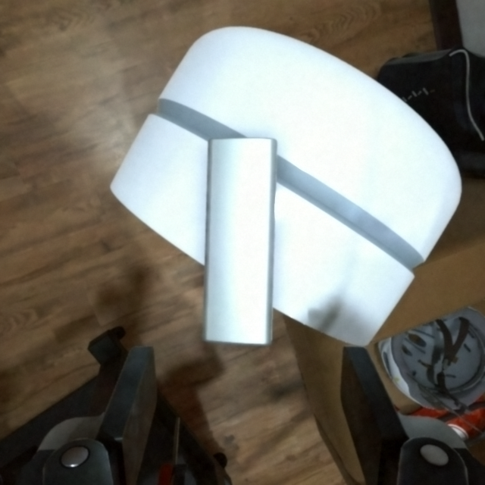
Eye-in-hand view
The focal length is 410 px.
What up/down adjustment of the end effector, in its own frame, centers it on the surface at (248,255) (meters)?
In the gripper's frame, the vertical correction needed to align with the surface at (248,255) is 0.016 meters up.
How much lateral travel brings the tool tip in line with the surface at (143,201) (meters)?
It's 0.053 meters to the left.
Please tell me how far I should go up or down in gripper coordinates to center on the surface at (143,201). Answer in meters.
Go 0.032 meters up.
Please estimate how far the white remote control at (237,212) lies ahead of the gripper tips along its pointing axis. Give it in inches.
Close to 2.5 inches.
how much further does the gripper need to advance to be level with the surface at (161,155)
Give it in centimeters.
The surface at (161,155) is 10.2 centimeters ahead.
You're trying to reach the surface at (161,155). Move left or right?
Looks like left.
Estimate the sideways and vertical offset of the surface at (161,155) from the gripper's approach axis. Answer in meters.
It's 0.044 meters to the left and 0.054 meters up in the gripper's frame.
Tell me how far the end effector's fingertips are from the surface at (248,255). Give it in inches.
2.4 inches.
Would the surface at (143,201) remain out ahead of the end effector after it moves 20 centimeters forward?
no
